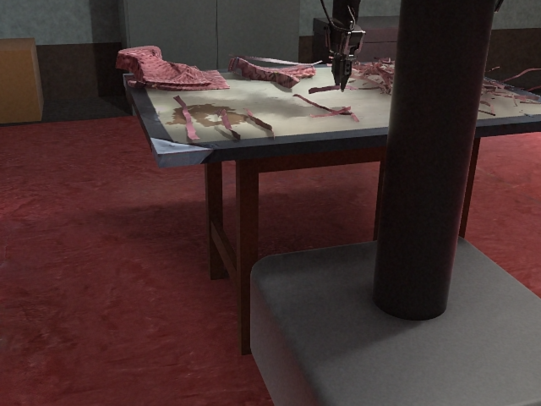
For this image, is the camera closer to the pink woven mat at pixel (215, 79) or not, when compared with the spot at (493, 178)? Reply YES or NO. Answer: YES.
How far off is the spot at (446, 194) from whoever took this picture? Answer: Roughly 0.91 m.
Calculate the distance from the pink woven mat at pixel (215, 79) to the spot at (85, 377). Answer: Roughly 0.72 m.
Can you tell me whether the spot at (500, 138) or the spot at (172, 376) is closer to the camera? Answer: The spot at (172, 376).
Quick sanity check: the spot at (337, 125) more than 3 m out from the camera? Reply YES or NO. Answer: NO.
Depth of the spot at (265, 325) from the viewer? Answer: Roughly 1.09 m.
